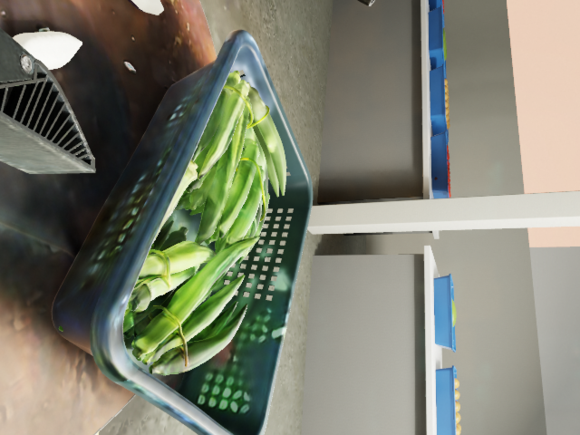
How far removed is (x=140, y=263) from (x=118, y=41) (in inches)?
9.13

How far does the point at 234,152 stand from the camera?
1.437 feet

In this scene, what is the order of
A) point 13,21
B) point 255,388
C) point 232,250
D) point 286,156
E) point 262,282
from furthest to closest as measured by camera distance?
point 286,156 > point 262,282 > point 255,388 > point 232,250 > point 13,21

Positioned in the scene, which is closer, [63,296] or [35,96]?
[35,96]

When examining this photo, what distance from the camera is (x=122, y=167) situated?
1.327 feet

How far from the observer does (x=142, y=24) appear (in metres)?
0.439

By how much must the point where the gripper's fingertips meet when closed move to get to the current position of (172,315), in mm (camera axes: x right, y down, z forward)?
(-10, 38, 178)

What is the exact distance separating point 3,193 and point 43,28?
0.128m

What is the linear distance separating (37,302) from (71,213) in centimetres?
7.1

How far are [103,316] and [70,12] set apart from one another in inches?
9.87

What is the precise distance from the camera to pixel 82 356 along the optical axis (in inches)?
13.89

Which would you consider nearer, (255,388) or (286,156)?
(255,388)

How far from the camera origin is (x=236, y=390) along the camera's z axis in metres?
0.465

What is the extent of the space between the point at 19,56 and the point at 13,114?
18 millimetres

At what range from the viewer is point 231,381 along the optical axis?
0.471m

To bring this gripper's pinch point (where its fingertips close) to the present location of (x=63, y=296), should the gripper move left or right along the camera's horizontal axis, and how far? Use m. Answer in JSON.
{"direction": "left", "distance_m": 0.078}

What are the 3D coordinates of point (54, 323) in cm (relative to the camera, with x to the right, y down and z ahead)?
(-17.1, 7.7, 32.3)

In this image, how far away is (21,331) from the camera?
0.304m

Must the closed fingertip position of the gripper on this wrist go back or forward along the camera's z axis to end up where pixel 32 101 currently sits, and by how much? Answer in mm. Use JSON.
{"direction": "back", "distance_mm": 50}

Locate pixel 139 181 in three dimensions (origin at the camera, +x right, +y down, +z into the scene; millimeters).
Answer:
(-124, -29, 368)

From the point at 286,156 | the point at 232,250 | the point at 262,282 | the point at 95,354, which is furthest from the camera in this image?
the point at 286,156

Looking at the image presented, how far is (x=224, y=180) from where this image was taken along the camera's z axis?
1.439 feet

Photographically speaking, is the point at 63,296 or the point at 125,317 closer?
the point at 63,296

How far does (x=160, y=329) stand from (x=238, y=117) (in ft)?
0.674

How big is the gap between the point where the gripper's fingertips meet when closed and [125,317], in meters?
0.181

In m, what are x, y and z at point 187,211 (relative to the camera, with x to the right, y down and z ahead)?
(-0.114, -0.006, 0.494)

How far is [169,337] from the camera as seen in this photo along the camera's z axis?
363 millimetres
